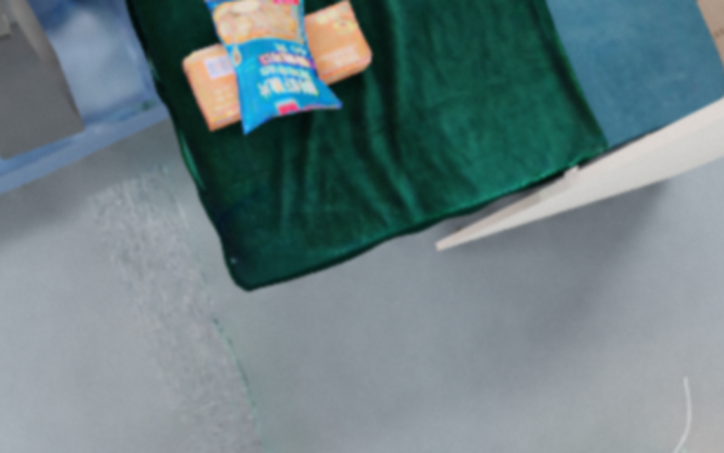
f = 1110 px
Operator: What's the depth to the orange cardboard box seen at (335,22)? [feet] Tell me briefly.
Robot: The depth is 4.6 feet.
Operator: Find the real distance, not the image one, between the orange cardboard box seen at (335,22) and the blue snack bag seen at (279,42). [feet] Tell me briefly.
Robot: About 0.3 feet.
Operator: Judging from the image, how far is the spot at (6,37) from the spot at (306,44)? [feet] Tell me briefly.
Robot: Close to 1.2 feet.
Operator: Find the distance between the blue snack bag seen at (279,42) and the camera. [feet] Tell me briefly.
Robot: 4.4 feet from the camera.
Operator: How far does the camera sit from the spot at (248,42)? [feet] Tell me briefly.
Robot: That's 4.4 feet.
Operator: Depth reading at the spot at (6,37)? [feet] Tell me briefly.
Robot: About 3.9 feet.
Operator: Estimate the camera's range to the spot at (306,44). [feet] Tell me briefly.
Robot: It's 4.5 feet away.
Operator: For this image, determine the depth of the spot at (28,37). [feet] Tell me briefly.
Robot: I'd estimate 4.2 feet.
